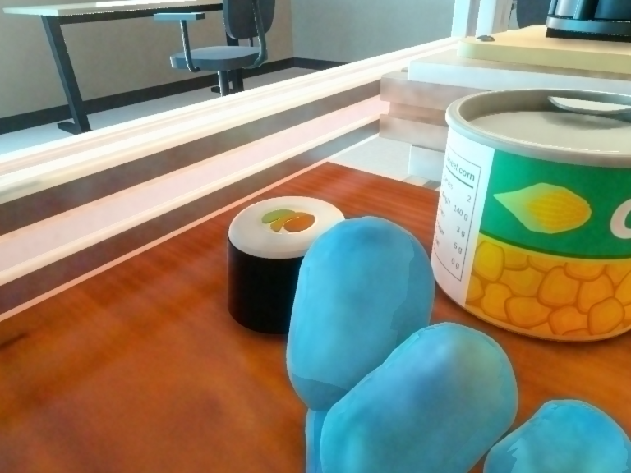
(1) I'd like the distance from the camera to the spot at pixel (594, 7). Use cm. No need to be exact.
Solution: 19 cm
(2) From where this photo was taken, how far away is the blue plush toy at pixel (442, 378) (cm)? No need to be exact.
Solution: 5 cm
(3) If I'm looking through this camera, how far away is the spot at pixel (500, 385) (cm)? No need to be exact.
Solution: 5 cm
